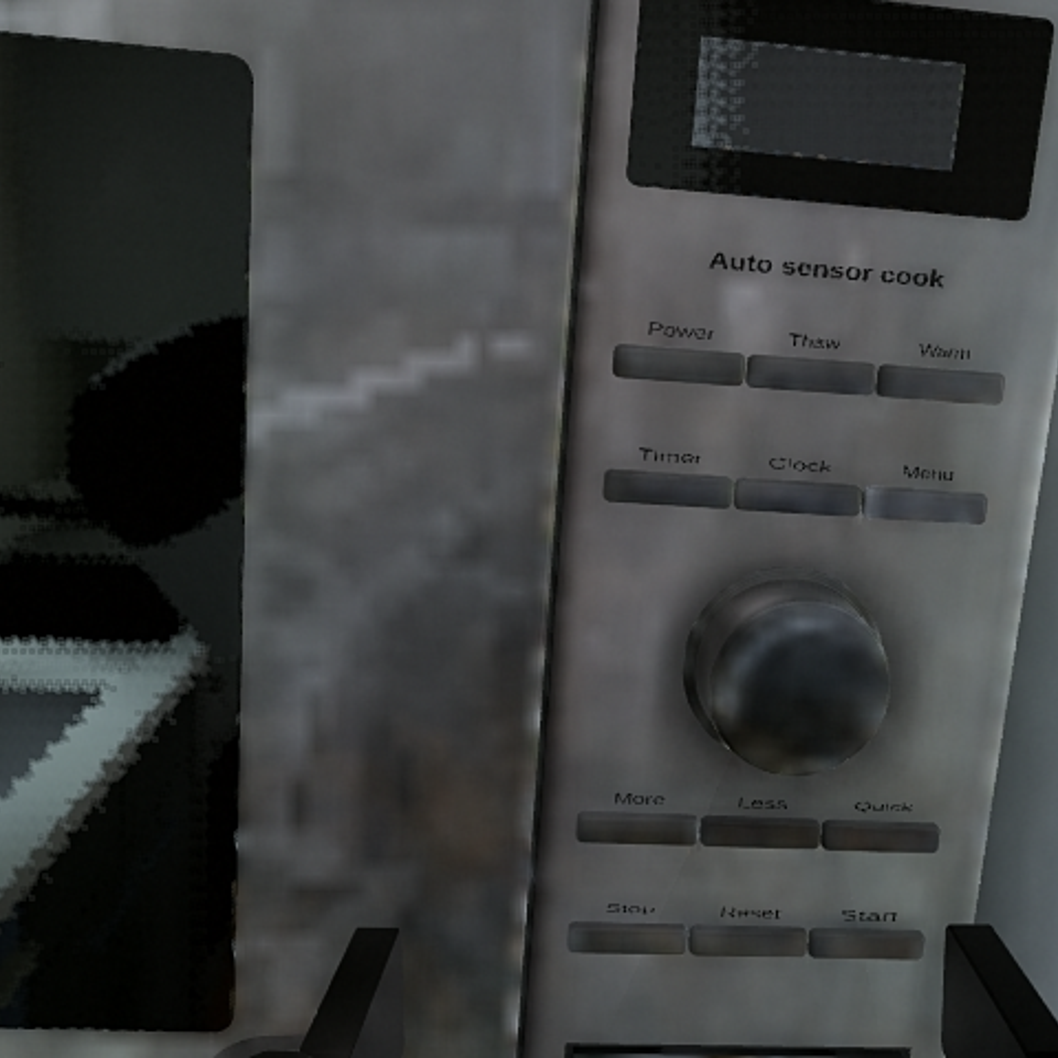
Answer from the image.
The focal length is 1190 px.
To grasp the microwave dial at (801, 662), the gripper must open about 3.5cm.
Along the camera's viewing axis, the microwave dial at (801, 662) is 19.7cm out.
